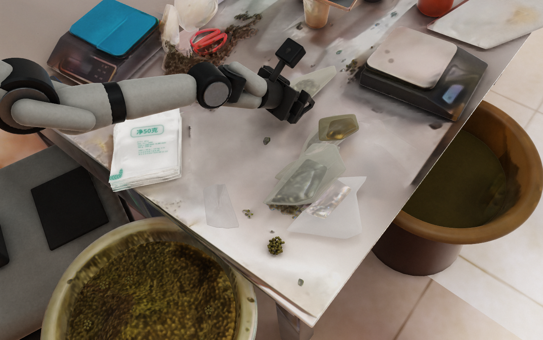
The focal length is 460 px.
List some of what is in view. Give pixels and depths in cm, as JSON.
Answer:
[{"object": "white plastic sack", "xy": [200, 15], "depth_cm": 108.6}, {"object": "digital scale", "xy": [64, 56], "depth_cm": 105.5}]

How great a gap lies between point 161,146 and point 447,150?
64.3 centimetres

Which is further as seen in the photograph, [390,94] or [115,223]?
[115,223]

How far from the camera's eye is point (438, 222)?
3.181 feet

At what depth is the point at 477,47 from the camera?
3.420 ft

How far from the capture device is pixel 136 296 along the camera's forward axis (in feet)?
2.81

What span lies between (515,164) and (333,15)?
21.45 inches

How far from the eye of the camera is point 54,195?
3.866 ft

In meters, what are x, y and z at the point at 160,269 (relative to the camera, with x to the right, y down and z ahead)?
(-0.220, 0.197, 0.913)

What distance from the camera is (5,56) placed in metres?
1.12

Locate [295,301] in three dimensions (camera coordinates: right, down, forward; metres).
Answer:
(0.039, 0.215, 0.756)

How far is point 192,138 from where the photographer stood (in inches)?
37.40

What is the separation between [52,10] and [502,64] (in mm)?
1116

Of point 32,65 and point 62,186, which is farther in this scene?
point 62,186

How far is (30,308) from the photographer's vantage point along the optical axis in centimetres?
103.0

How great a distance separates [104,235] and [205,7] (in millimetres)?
570

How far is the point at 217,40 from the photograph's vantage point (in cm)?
110.5

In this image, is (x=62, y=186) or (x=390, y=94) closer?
(x=390, y=94)
